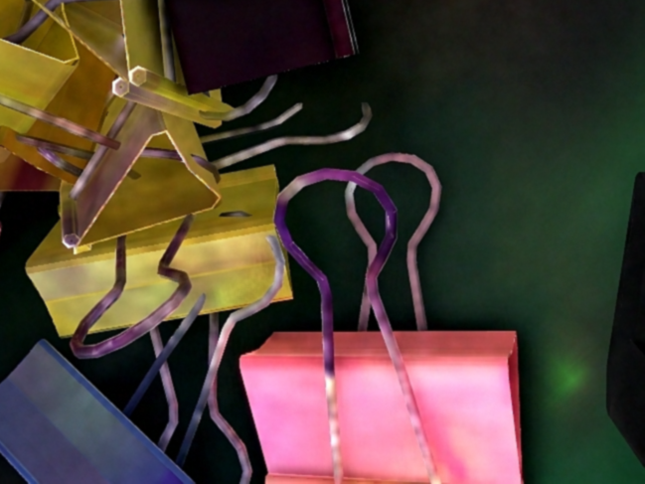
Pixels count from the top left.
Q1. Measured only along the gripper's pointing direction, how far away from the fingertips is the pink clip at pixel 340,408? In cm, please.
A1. 4.9 centimeters

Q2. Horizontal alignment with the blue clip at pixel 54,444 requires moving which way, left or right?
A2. Left

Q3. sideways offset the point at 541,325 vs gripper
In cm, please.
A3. Right by 4.3 centimeters

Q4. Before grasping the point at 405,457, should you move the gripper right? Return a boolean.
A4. True

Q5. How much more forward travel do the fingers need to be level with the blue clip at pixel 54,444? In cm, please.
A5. 5.1 centimeters

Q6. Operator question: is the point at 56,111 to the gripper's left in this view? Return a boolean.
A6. True

